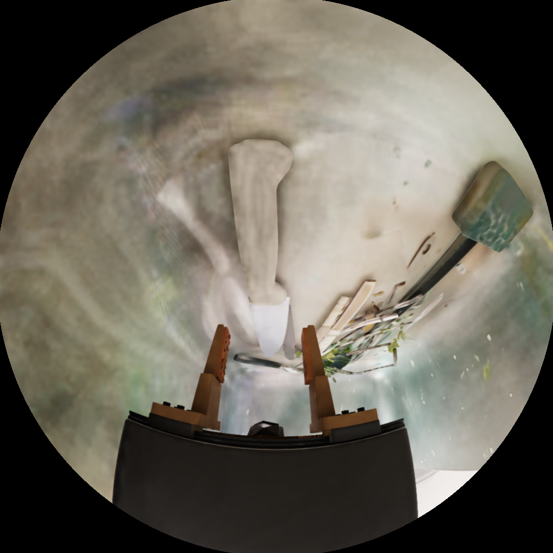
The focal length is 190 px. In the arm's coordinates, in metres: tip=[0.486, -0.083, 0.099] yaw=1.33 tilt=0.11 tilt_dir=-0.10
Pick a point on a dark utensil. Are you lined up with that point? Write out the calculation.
Dark utensil: at (433, 277)
Spot straight below the gripper: (266, 288)
Error right in the image ≈ 0.175 m
Error up in the image ≈ -0.002 m
Image right, in the arm's axes = (cos(yaw), sin(yaw)) = (cos(1.33), sin(1.33)) = (0.238, 0.971)
Image up, in the arm's axes = (-sin(yaw), cos(yaw)) = (-0.971, 0.238)
Move = error right * image right + error up * image up = 0.175 * (0.238, 0.971) + (-0.002) * (-0.971, 0.238) = (0.044, 0.169) m
Goal = tip + move = (0.486, -0.083) + (0.044, 0.169) = (0.530, 0.086) m
Length of the move = sqrt(0.044^2 + 0.169^2) = 0.175 m
Lined up (within 0.02 m)? 0.175 >= 0.02, so no
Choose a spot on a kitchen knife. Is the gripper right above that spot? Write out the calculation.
Kitchen knife: at (250, 211)
Spot straight below the gripper: (266, 288)
Error right in the image ≈ -0.005 m
Error up in the image ≈ 0.067 m
Image right, in the arm's axes = (cos(yaw), sin(yaw)) = (cos(1.33), sin(1.33)) = (0.238, 0.971)
Image up, in the arm's axes = (-sin(yaw), cos(yaw)) = (-0.971, 0.238)
Move = error right * image right + error up * image up = -0.005 * (0.238, 0.971) + 0.067 * (-0.971, 0.238) = (-0.066, 0.011) m
Goal = tip + move = (0.486, -0.083) + (-0.066, 0.011) = (0.420, -0.072) m
Length of the move = sqrt((-0.066)^2 + 0.011^2) = 0.067 m
Lined up (within 0.02 m)? 0.067 >= 0.02, so no
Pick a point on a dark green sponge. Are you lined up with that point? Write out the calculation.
Dark green sponge: at (478, 221)
Spot straight below the gripper: (266, 288)
Error right in the image ≈ 0.162 m
Error up in the image ≈ 0.080 m
Image right, in the arm's axes = (cos(yaw), sin(yaw)) = (cos(1.33), sin(1.33)) = (0.238, 0.971)
Image up, in the arm's axes = (-sin(yaw), cos(yaw)) = (-0.971, 0.238)
Move = error right * image right + error up * image up = 0.162 * (0.238, 0.971) + 0.080 * (-0.971, 0.238) = (-0.039, 0.176) m
Goal = tip + move = (0.486, -0.083) + (-0.039, 0.176) = (0.447, 0.093) m
Length of the move = sqrt((-0.039)^2 + 0.176^2) = 0.180 m
Lined up (within 0.02 m)? 0.180 >= 0.02, so no
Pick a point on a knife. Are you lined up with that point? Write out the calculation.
Knife: at (269, 363)
Spot straight below the gripper: (266, 288)
Error right in the image ≈ -0.006 m
Error up in the image ≈ -0.228 m
Image right, in the arm's axes = (cos(yaw), sin(yaw)) = (cos(1.33), sin(1.33)) = (0.238, 0.971)
Image up, in the arm's axes = (-sin(yaw), cos(yaw)) = (-0.971, 0.238)
Move = error right * image right + error up * image up = -0.006 * (0.238, 0.971) + (-0.228) * (-0.971, 0.238) = (0.220, -0.060) m
Goal = tip + move = (0.486, -0.083) + (0.220, -0.060) = (0.706, -0.143) m
Length of the move = sqrt(0.220^2 + (-0.060)^2) = 0.228 m
Lined up (within 0.02 m)? 0.228 >= 0.02, so no
